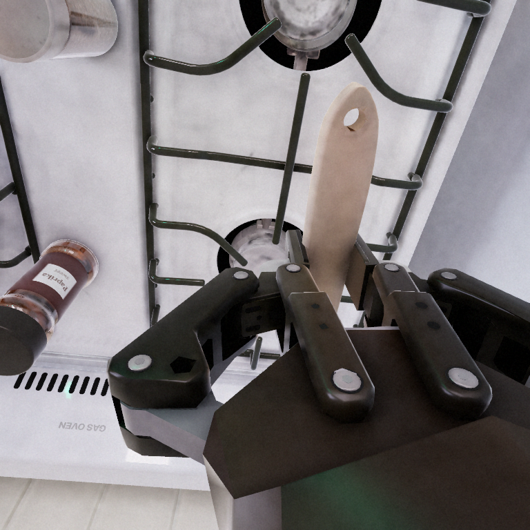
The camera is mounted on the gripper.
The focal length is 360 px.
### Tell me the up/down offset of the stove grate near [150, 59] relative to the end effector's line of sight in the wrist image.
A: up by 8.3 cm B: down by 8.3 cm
A: up by 8.3 cm

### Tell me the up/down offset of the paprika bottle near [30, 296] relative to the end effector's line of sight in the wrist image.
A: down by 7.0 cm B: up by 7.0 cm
A: down by 7.0 cm

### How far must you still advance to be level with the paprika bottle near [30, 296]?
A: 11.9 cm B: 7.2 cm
B: 7.2 cm

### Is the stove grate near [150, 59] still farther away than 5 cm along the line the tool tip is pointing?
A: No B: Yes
B: Yes

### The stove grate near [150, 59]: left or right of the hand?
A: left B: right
A: left

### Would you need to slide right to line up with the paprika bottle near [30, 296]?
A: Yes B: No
B: No

